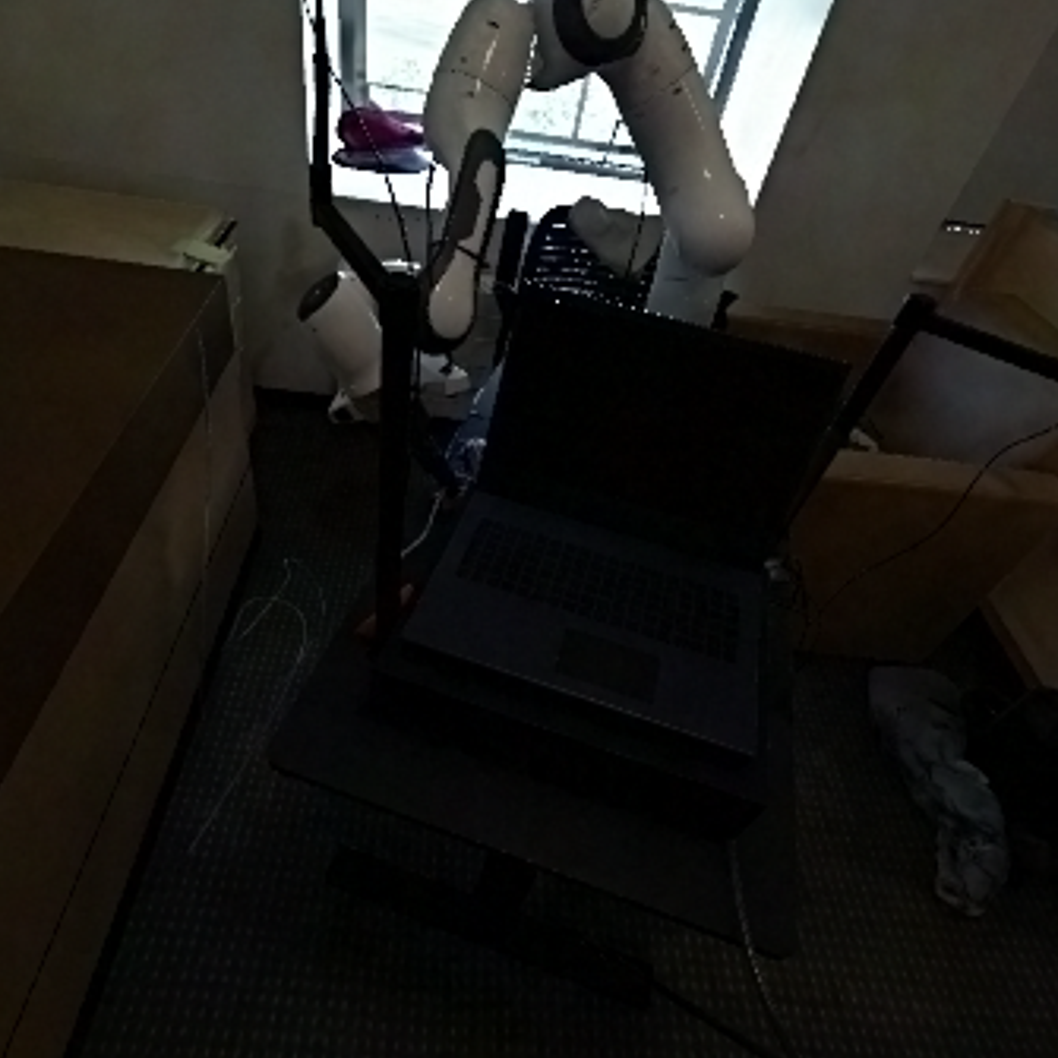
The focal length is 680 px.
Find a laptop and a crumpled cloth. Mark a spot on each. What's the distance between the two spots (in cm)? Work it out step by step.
Laptop: at (724, 431), depth ≈ 82.9 cm
Crumpled cloth: at (974, 841), depth ≈ 147.2 cm
Difference in the image plane ≈ 109.4 cm
Depth difference = 147.2 - 82.9 = 64.3 cm
Straight-line distance = √(difference in the image plane² + depth difference²) = √(109.4² + 64.3²) = 126.9 cm
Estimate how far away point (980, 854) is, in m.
1.462
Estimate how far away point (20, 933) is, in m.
0.878
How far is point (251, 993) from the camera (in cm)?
117.8
